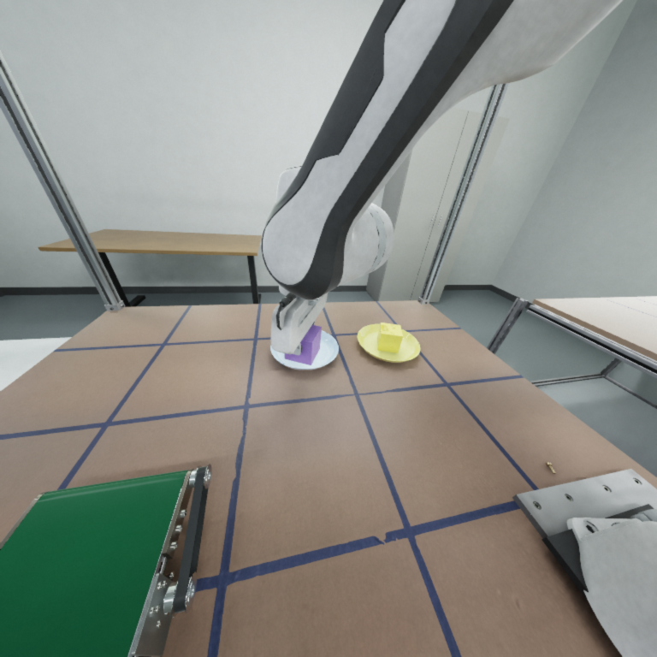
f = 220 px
Looking at the yellow plate at (369, 344) and the surface at (471, 419), what sits nearer the lens is the surface at (471, 419).
Behind the surface at (379, 145), at a greater camera distance, sits the yellow block at (388, 337), by 46 centimetres.
Of the surface at (377, 149) and the surface at (94, 389), the camera is farther from the surface at (94, 389).
